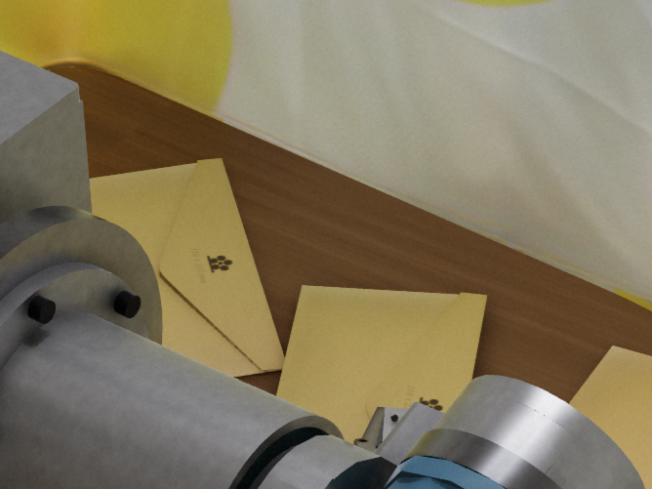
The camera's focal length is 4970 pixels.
Which one is closer up, the spot at pixel [200, 273] or the spot at pixel [42, 75]? Return JSON.
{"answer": "spot at pixel [42, 75]"}
Let me know the depth of the spot at pixel [295, 369]. (in cm) Return JSON.
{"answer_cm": 280}
What distance separates the spot at pixel [253, 331] from the camera, in cm? Return JSON.
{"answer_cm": 284}
How far does the spot at pixel [200, 417] lie from the point of view of this shot, in cm? Return JSON.
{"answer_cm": 189}
how far is the spot at pixel [18, 79] from the spot at pixel [42, 75] in real life
(in cm) Return JSON.
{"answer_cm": 1}
What is the distance between the spot at pixel [253, 331] and the spot at pixel [50, 149], measured point to point, in cm? Return JSON.
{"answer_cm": 86}
